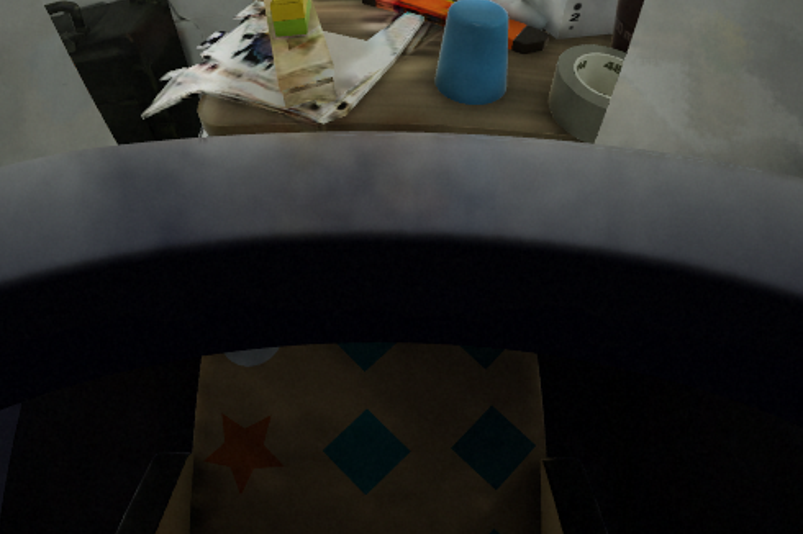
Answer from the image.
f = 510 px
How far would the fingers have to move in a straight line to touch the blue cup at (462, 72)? About 447 millimetres.
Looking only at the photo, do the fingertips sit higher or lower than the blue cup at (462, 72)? Lower.
